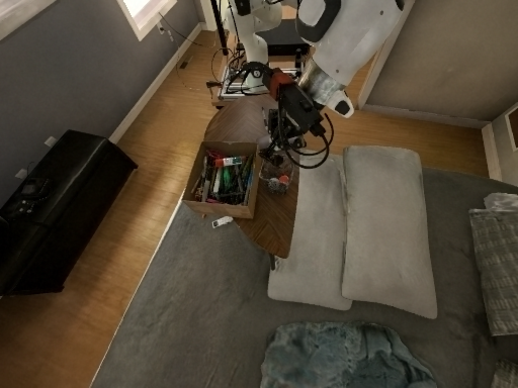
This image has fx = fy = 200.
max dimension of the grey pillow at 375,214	0.716 m
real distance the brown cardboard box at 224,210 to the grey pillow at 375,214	0.653 m
